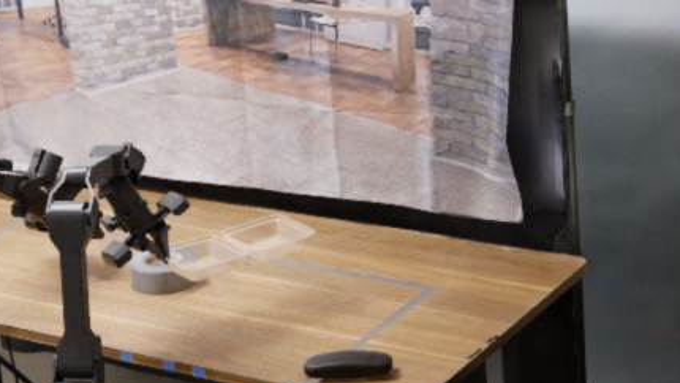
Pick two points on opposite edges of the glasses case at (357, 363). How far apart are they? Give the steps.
Actual span ≈ 16.2 cm
Edge pixels: (303, 367), (392, 361)
Span in the image = √((392 − 303)² + (367 − 361)²) = 89 px
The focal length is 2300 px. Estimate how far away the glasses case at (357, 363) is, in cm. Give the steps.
Depth = focal length × actual span / span in the image = 2300 × 16.2 / 89 = 418.7 cm
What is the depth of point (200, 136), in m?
5.019
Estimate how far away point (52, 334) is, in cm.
449.9
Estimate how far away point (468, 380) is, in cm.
496.6
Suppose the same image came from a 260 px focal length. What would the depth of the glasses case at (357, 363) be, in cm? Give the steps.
Depth = focal length × actual span / span in the image = 260 × 16.2 / 89 = 47.3 cm
